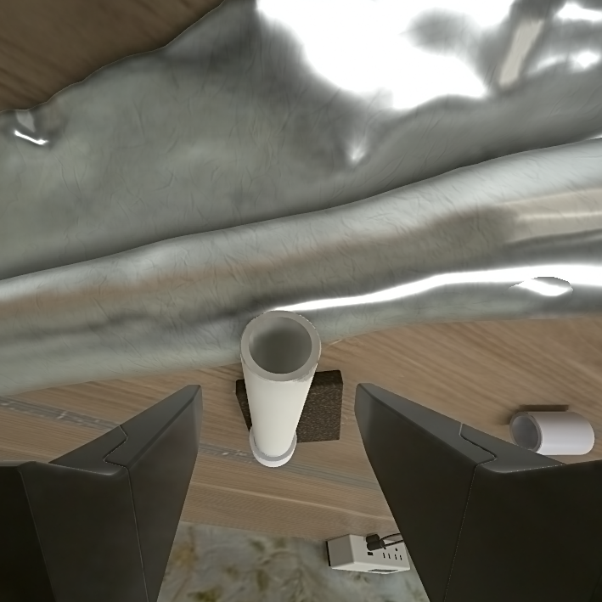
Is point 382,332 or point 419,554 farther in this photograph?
point 382,332

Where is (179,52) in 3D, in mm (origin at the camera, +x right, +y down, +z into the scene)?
(-39, -75, 114)

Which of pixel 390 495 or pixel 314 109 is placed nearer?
pixel 390 495

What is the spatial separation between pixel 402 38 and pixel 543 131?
7.0 cm

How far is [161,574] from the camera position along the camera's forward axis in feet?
0.215

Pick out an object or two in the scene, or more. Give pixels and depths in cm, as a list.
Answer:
- white power strip (396, 557): 61.8 cm
- white tube (276, 388): 11.1 cm
- short white hollow cylinder (567, 430): 29.6 cm

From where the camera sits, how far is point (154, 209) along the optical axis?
5.83 inches

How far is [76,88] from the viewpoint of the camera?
0.372ft

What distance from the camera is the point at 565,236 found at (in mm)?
135

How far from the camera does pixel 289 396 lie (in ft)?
0.392

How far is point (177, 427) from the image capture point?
0.076m

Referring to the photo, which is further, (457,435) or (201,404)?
(201,404)

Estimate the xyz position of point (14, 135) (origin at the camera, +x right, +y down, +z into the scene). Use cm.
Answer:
(-10.1, -5.7, 11.6)

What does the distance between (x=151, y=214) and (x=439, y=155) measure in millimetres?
117

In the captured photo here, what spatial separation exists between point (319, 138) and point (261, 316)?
6.6cm

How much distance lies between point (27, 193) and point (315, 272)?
12.0 cm

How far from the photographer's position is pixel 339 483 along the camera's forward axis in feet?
1.358

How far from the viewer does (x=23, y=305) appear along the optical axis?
0.138 metres
